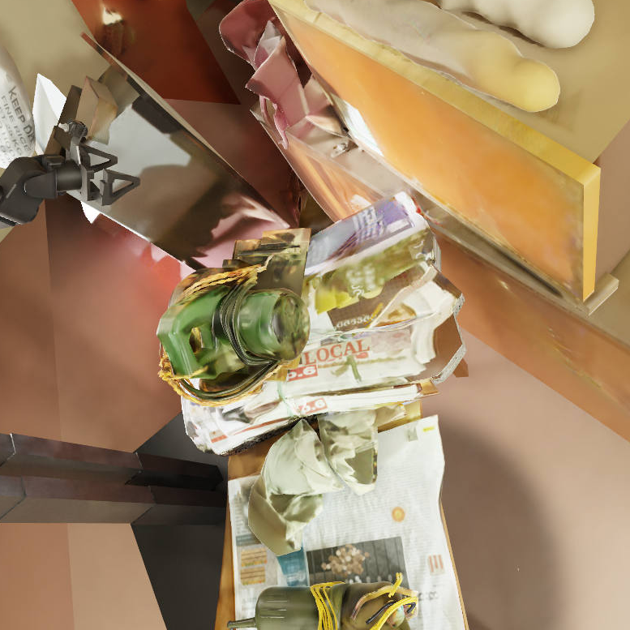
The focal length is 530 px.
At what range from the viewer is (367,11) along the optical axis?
62.9 cm

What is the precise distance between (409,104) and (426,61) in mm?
105

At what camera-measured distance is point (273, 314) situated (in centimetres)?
78.8

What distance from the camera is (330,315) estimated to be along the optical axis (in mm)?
933

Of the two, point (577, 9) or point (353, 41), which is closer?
point (577, 9)

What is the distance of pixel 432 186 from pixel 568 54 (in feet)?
1.241

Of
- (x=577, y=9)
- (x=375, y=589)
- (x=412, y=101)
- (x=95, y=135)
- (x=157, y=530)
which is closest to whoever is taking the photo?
(x=577, y=9)

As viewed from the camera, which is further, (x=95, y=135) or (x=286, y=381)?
(x=95, y=135)

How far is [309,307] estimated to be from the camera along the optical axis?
94.9 cm

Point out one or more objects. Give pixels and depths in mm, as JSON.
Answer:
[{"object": "green cloth", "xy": [354, 443], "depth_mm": 861}]

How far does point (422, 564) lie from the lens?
823 mm

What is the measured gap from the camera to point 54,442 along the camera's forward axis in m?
1.121

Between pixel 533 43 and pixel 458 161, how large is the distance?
180 millimetres

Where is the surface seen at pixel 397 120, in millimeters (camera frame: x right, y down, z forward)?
(125, -293, 785)

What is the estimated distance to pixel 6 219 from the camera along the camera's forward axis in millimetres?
982

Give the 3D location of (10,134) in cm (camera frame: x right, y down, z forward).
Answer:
(-69.8, -41.6, 121.7)

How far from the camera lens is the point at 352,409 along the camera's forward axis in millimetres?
901

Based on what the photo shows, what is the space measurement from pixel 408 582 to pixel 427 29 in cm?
76.6
